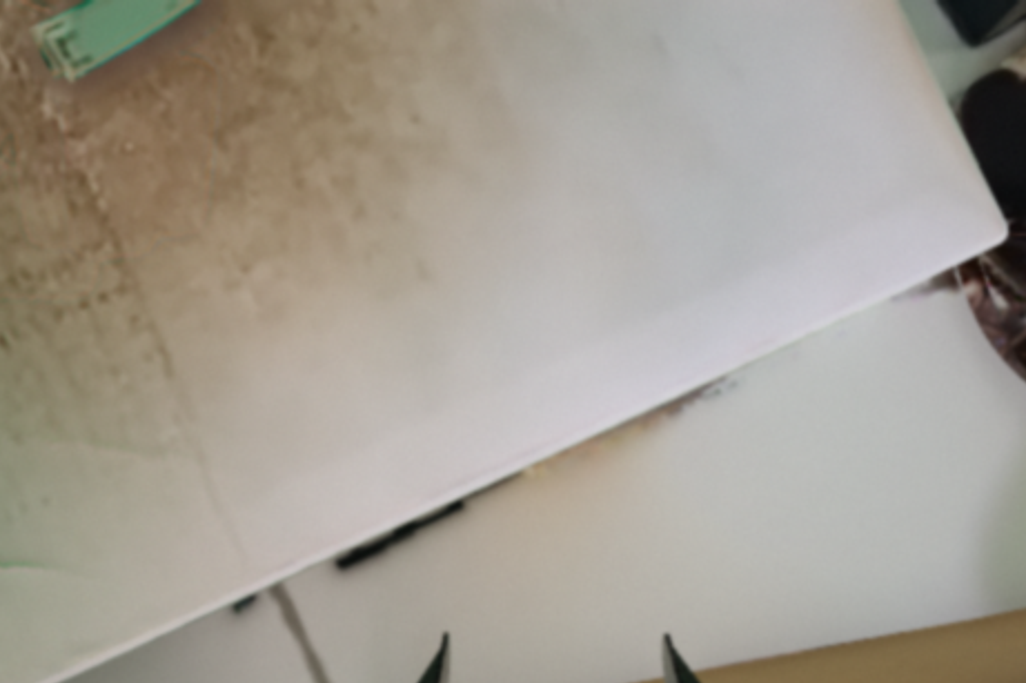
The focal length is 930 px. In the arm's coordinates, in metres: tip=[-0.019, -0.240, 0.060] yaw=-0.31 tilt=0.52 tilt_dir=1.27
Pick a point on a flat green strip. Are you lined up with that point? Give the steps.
Flat green strip: pixel (76, 52)
Spot straight below the gripper: (550, 555)
Gap right in the picture: about -0.091 m
Gap up in the picture: about 0.107 m
Picture right, in the arm's axes = (cos(yaw), sin(yaw)) = (cos(-0.31), sin(-0.31)) = (0.952, -0.305)
Picture up, in the arm's axes = (-sin(yaw), cos(yaw)) = (0.305, 0.952)
Move = gap right * picture right + gap up * picture up = -0.091 * (0.952, -0.305) + 0.107 * (0.305, 0.952) = (-0.054, 0.130) m
New position = tip + move = (-0.019, -0.240) + (-0.054, 0.130) = (-0.073, -0.110) m
Distance to move = sqrt((-0.054)^2 + 0.130^2) = 0.141 m
Lined up (within 0.02 m)? 0.141 >= 0.02, so no
